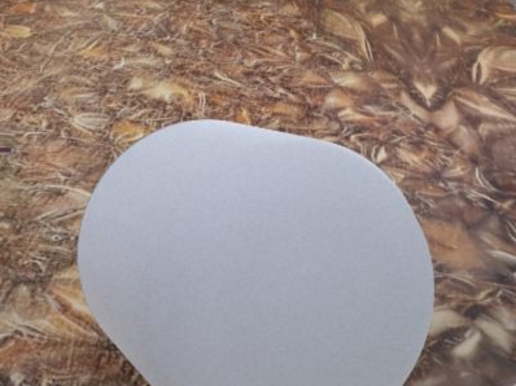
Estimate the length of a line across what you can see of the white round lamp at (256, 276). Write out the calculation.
Real size ≈ 12.0 cm
Edge pixels: (142, 376), (379, 169)
Apparent size = √((379 − 142)² + (376 − 169)²) = 315 px
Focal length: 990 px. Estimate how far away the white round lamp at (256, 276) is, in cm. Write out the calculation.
Depth = focal length × real size / apparent size = 990 × 12.0 / 315 = 37.7 cm
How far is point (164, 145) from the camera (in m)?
0.434
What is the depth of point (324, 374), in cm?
37.2
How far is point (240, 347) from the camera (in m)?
0.360
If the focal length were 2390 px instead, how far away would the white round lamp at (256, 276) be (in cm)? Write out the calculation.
Depth = focal length × real size / apparent size = 2390 × 12.0 / 315 = 91.0 cm
